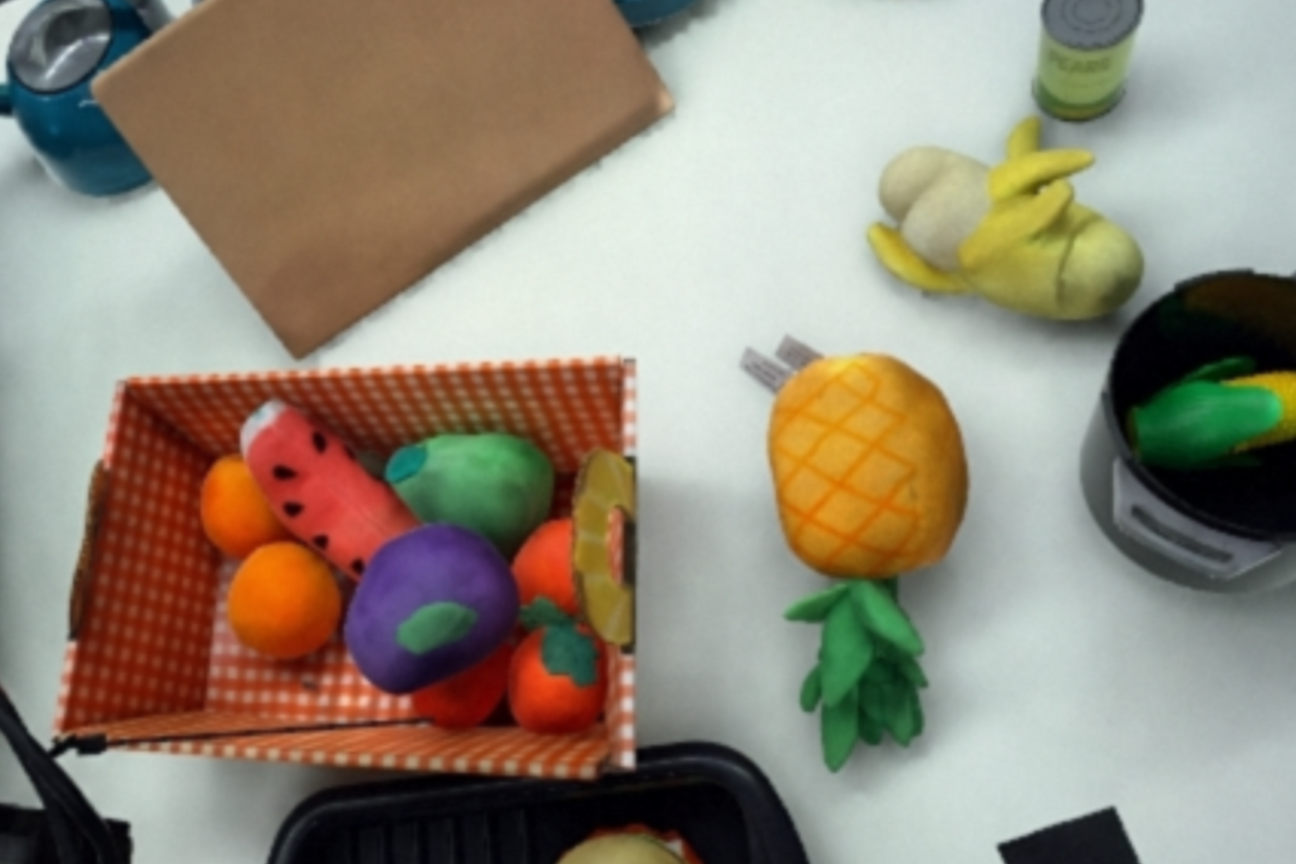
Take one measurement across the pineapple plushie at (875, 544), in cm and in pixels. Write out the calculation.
True span ~ 16.8 cm
Edges: (843, 356), (909, 741)
Span in pixels = sqrt((909 - 843)**2 + (741 - 356)**2) = 391 px
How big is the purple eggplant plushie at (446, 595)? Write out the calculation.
True span ~ 7.9 cm
Edges: (347, 645), (507, 565)
Span in pixels = sqrt((507 - 347)**2 + (645 - 565)**2) = 179 px
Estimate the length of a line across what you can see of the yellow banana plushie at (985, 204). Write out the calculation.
True span ~ 11.5 cm
Edges: (879, 179), (1134, 239)
Span in pixels = sqrt((1134 - 879)**2 + (239 - 179)**2) = 262 px
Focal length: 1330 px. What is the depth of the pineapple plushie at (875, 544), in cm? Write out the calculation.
Depth = focal length * true span / span in pixels = 1330 * 16.8 / 391 = 57.1 cm
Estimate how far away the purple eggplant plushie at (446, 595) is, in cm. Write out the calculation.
Depth = focal length * true span / span in pixels = 1330 * 7.9 / 179 = 58.7 cm
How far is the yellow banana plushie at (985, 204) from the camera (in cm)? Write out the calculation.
Depth = focal length * true span / span in pixels = 1330 * 11.5 / 262 = 58.4 cm
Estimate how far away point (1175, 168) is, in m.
0.64
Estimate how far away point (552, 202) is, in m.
0.73
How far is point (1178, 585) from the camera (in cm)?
55.8
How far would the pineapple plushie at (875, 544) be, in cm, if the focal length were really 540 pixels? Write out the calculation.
Depth = focal length * true span / span in pixels = 540 * 16.8 / 391 = 23.2 cm
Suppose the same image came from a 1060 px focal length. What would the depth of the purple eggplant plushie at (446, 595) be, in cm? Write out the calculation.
Depth = focal length * true span / span in pixels = 1060 * 7.9 / 179 = 46.8 cm
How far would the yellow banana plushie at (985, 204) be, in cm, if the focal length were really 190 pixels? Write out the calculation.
Depth = focal length * true span / span in pixels = 190 * 11.5 / 262 = 8.3 cm
